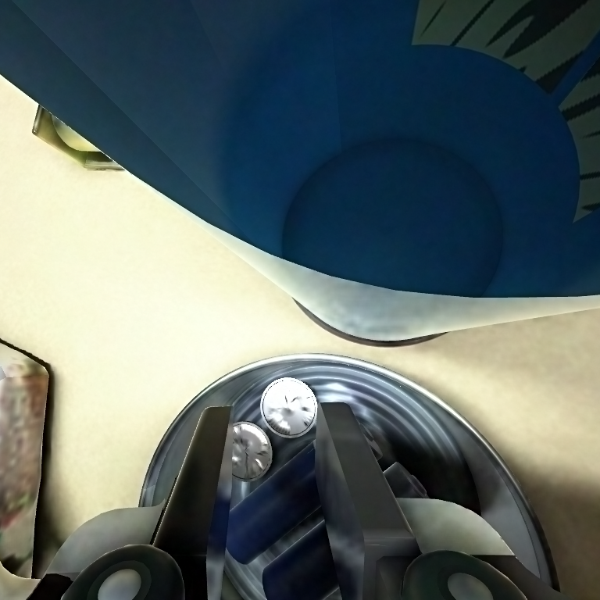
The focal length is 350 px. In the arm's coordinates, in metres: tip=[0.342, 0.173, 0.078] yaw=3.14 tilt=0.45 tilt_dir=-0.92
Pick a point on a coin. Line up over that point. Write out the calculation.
Coin: at (283, 404)
Where the gripper would land: (296, 420)
Error right in the image ≈ -0.004 m
Error up in the image ≈ 0.004 m
Image right, in the arm's axes = (cos(yaw), sin(yaw)) = (cos(3.14), sin(3.14)) = (-1.000, 0.002)
Image up, in the arm's axes = (-sin(yaw), cos(yaw)) = (-0.002, -1.000)
Move = error right × image right + error up × image up = -0.004 × (-1.000, 0.002) + 0.004 × (-0.002, -1.000) = (0.004, -0.004) m
Target = tip + move = (0.342, 0.173) + (0.004, -0.004) = (0.346, 0.169) m
Length of the move = √(0.004² + (-0.004)²) = 0.006 m
Lined up to begin with (within 0.02 m)? 0.006 < 0.02, so yes
